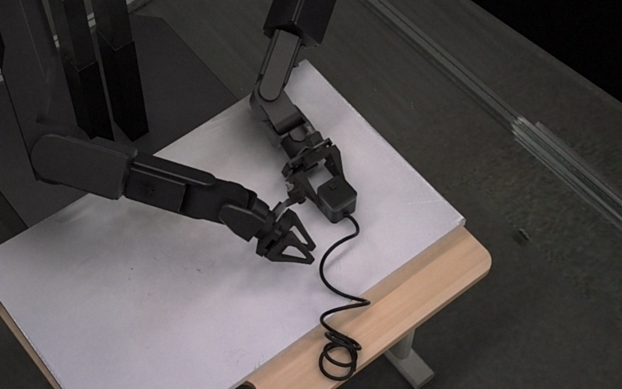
For this image, determine the depth of the point at (209, 117). Reply in plain English.
Its depth is about 2.95 meters.
is the black cube power socket at (340, 196) further away than 4 meters from cam
Answer yes or no.
No.
What depth does the camera see the point at (138, 386) at? Reply in plain English.
Approximately 2.12 meters.
Distance of the point at (276, 375) from the lens? Reply in plain English.
Estimated at 2.16 meters.
How far from the point at (189, 149) is the black cube power socket at (340, 196)? Reply in plain English.
Looks like 0.34 meters.
The point at (189, 149) is how far from the camera? Reply in plain English.
The point at (189, 149) sits about 2.39 meters away.
